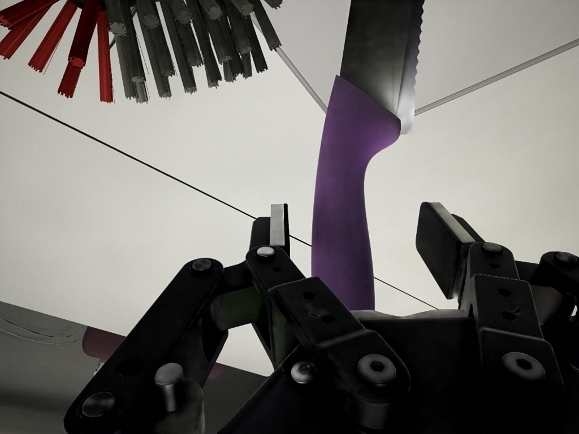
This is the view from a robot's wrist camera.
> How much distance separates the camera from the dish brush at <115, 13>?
0.101 meters.
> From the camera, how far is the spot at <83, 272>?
0.767 meters.
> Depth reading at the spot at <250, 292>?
0.116 meters.
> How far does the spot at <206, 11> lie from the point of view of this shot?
0.107 meters.
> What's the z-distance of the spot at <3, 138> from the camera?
0.469 meters.
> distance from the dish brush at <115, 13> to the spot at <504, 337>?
0.114 meters.
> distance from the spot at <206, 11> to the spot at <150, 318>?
0.080 meters.
